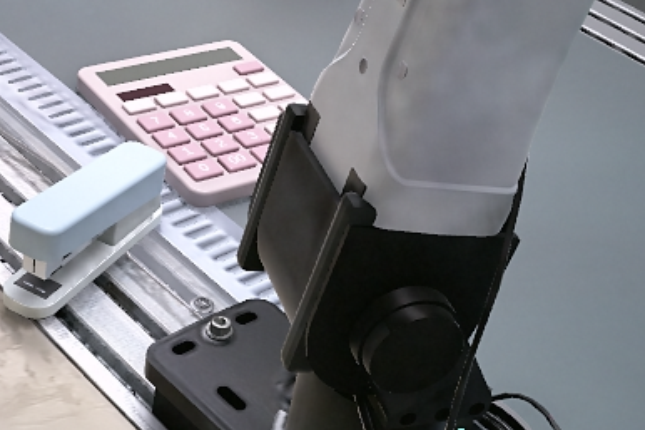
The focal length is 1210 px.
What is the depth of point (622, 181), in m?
0.735
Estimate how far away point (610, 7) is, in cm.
95.1
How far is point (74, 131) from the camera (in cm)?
69.6
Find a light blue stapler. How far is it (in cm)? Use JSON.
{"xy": [71, 240], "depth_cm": 55.0}
